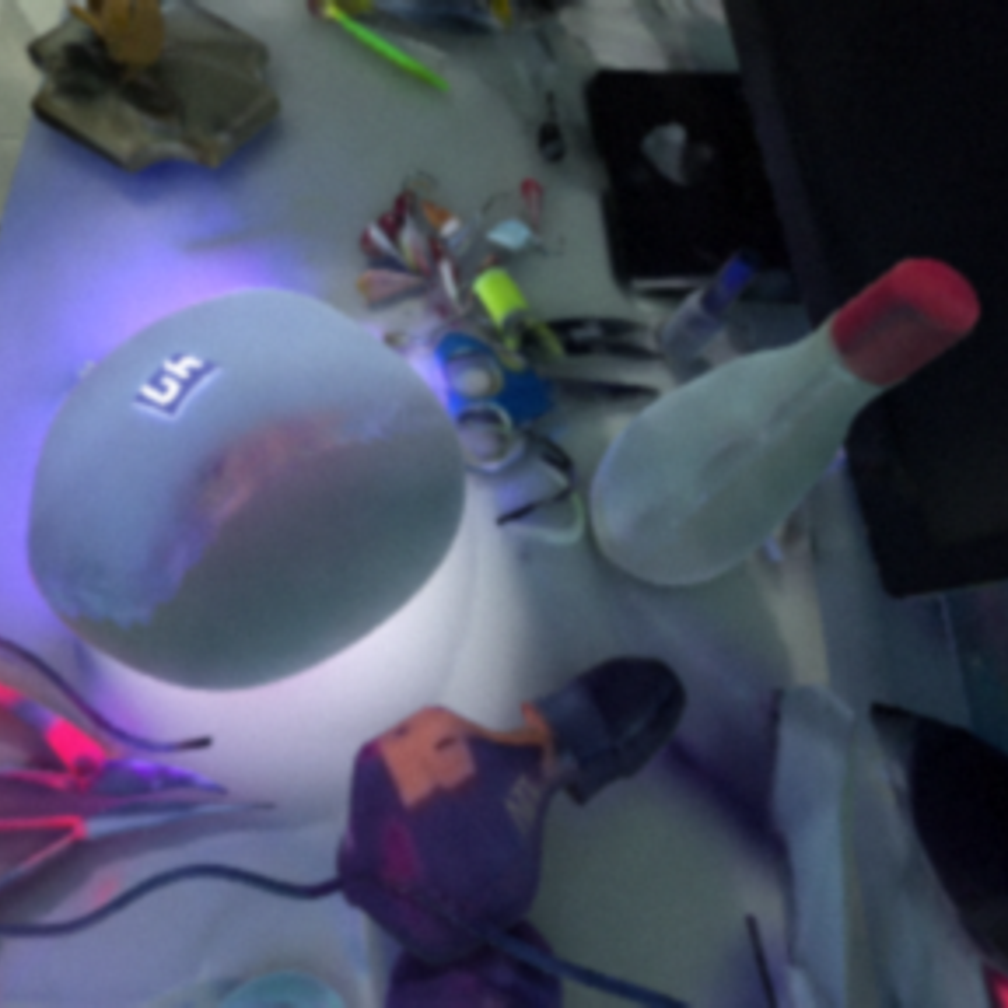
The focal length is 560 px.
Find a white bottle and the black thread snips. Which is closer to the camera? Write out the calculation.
White bottle: pixel (666, 523), depth ≈ 23.9 cm
Black thread snips: pixel (544, 344), depth ≈ 33.7 cm
Depths: 23.9 < 33.7
Closer to the camera: white bottle
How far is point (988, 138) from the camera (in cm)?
19.3
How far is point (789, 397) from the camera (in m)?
0.18
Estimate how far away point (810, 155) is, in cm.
26.7
